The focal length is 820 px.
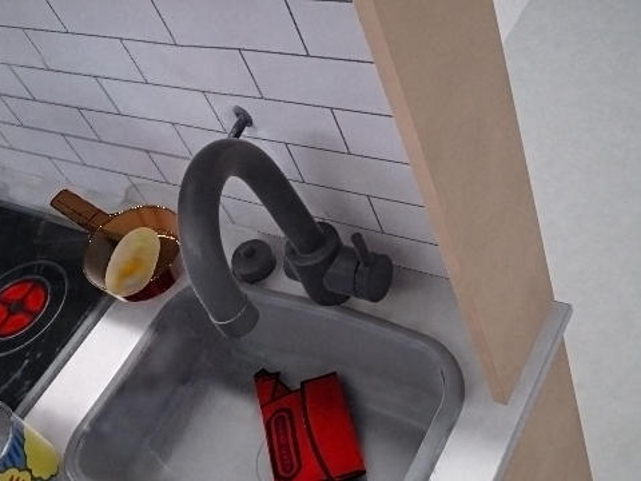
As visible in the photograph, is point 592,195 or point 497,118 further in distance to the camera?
point 592,195

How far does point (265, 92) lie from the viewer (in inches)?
19.39

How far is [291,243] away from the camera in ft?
1.75

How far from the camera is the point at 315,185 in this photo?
0.55 m

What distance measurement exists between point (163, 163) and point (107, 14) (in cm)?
14.7

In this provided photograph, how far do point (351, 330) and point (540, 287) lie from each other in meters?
0.13

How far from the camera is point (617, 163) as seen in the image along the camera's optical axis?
146.0 cm

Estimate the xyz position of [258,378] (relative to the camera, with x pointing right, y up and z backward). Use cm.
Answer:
(-4.7, -10.4, -62.4)

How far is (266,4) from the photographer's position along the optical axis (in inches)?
16.92

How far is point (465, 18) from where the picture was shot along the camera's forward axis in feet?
1.11

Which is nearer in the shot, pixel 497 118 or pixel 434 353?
pixel 497 118

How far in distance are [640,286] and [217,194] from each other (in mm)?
1026

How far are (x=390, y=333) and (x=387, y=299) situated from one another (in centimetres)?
3.3

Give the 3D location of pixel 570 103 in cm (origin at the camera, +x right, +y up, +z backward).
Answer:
(49.0, 26.8, -159.6)

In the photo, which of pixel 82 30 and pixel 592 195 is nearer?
pixel 82 30

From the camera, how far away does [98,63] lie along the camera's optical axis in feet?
1.86

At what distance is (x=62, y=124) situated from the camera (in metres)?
0.67
